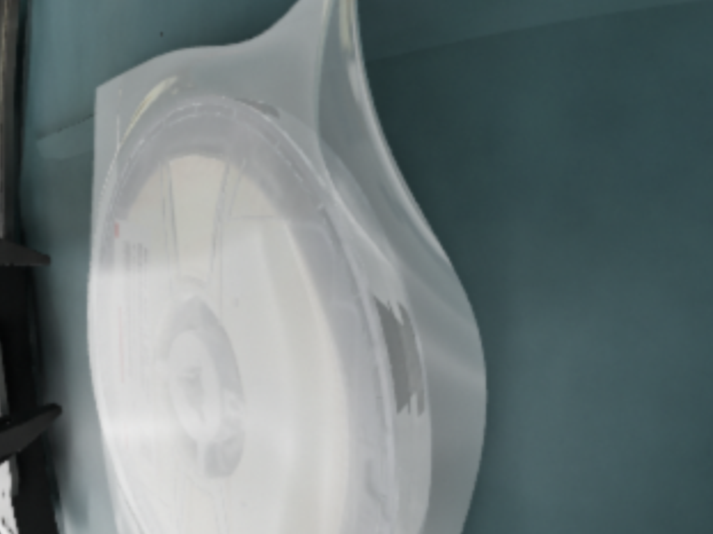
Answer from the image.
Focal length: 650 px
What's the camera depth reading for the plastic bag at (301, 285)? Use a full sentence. In camera coordinates, the plastic bag at (301, 285) has a depth of 141 mm.
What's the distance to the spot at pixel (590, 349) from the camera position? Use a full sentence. Along the camera's viewing axis, the spot at pixel (590, 349) is 110 mm out.
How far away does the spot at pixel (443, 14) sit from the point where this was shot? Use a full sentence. The range from the camera to the spot at pixel (443, 14) is 129 mm.
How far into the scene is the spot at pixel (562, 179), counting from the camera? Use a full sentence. The depth of the spot at pixel (562, 179) is 112 mm.
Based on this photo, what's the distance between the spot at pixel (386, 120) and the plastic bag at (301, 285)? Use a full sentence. Measured in 3D, the distance from the spot at pixel (386, 120) to the plastic bag at (301, 285) is 42 mm.
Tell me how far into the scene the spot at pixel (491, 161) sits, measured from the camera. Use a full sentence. The spot at pixel (491, 161) lies at roughly 124 mm from the camera.
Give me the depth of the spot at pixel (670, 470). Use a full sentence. The spot at pixel (670, 470) appears at a camera distance of 98 mm.
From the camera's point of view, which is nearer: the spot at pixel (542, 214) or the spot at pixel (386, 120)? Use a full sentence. Depth-wise, of the spot at pixel (542, 214) and the spot at pixel (386, 120), the nearer is the spot at pixel (542, 214).
